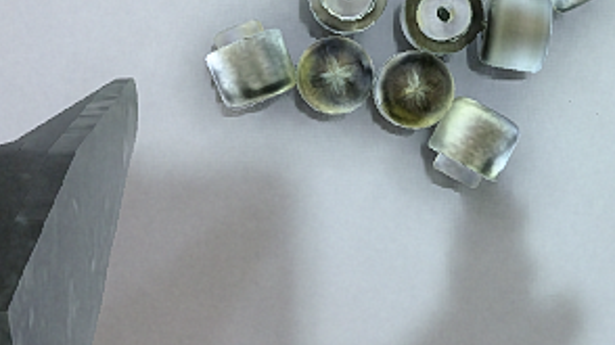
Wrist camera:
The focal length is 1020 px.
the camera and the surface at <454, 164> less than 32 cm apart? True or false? true
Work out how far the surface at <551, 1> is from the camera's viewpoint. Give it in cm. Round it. 19 cm
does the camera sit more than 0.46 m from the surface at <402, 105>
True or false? false
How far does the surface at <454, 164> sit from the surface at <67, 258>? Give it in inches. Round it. 4 in
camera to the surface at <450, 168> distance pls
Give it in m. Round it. 0.19 m
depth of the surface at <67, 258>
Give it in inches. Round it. 4 in
